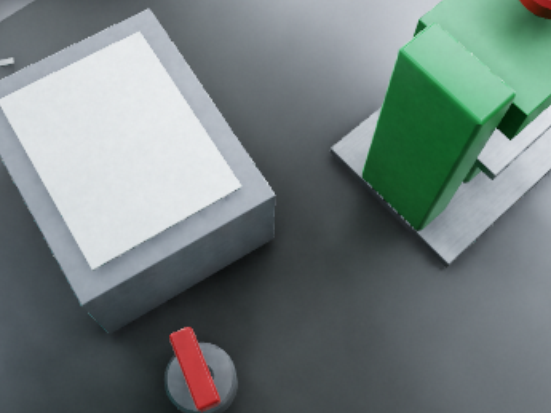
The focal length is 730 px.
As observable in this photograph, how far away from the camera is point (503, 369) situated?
0.488 m

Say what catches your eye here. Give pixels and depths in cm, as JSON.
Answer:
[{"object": "grey box", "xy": [182, 257], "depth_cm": 44.5}, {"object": "card", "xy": [88, 152], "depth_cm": 45.1}, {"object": "machine", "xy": [497, 51], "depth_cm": 39.3}, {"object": "red handle", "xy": [195, 372], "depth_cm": 40.7}]

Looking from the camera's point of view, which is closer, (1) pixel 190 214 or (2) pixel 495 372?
(1) pixel 190 214

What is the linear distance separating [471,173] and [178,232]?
0.212m

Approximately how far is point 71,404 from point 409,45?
308mm

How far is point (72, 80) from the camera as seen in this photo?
1.539 feet

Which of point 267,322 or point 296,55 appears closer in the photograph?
point 267,322

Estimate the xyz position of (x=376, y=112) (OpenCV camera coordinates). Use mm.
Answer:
(75, -71, 549)

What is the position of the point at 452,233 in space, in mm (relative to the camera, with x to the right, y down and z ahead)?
(125, 19, 514)

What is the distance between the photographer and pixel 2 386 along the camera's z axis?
0.480 meters

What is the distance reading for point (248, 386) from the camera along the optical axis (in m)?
0.482

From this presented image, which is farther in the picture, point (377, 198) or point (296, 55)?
point (296, 55)

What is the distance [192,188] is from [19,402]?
18.2cm

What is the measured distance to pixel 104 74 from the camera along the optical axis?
471 mm

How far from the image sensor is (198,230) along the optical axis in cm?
43.6

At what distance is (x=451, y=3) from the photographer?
1.325 ft

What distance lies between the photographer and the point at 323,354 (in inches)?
19.29

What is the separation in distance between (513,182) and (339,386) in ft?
0.638
